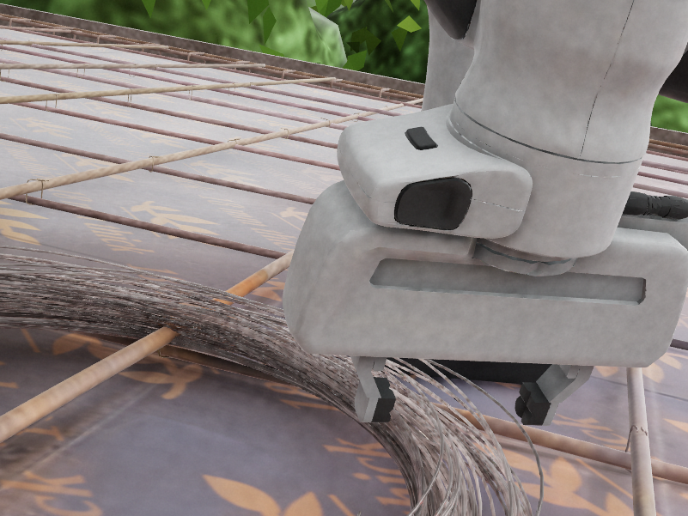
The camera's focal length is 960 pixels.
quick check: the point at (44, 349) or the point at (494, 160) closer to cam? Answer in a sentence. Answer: Weighing the point at (44, 349) against the point at (494, 160) for camera distance, the nearer is the point at (494, 160).
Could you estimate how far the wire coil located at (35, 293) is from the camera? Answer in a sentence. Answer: In this image, the depth of the wire coil located at (35, 293) is roughly 59.3 cm.
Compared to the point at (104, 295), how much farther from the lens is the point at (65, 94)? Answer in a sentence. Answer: The extra depth of the point at (65, 94) over the point at (104, 295) is 96.6 cm.
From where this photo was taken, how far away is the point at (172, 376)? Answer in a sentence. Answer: The camera sees the point at (172, 376) at a depth of 61.9 cm.
